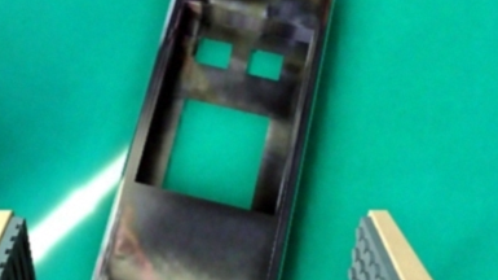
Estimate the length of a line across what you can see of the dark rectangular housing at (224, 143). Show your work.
True span ≈ 5.5 cm
Opposite edges: (135, 121), (302, 163)
Span in pixels = √((302 - 135)² + (163 - 121)²) = 172 px
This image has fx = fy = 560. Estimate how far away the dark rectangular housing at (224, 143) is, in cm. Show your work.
Distance = focal length × true span / span in pixels = 560 × 5.5 / 172 = 17.9 cm
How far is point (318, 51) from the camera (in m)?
0.190
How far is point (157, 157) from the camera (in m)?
0.192
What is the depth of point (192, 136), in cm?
19.5
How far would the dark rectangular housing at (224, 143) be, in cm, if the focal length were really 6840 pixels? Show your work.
Distance = focal length × true span / span in pixels = 6840 × 5.5 / 172 = 218.7 cm
